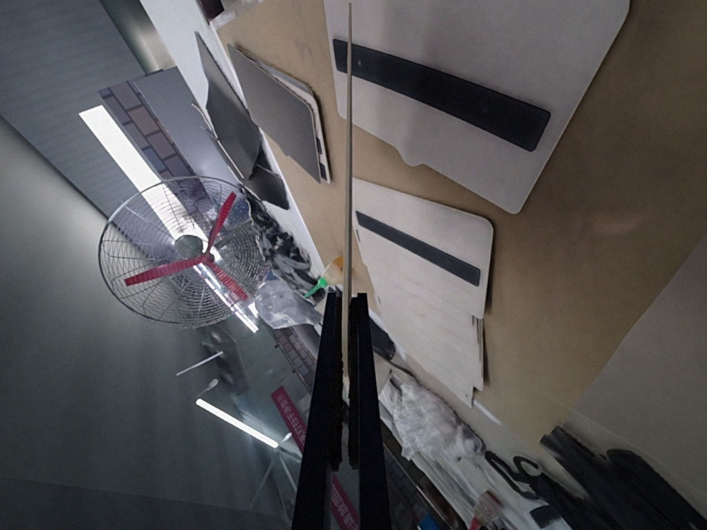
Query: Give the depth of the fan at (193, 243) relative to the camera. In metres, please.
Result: 1.454 metres
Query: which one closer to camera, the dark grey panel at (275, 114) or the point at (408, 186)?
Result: The point at (408, 186)
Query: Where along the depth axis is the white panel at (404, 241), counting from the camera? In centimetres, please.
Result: 44.3 centimetres
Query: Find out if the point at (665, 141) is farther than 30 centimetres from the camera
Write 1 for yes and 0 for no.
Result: 0
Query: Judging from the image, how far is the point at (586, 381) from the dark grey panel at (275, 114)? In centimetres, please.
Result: 64.1 centimetres
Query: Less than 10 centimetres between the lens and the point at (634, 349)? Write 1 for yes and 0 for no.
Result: 0
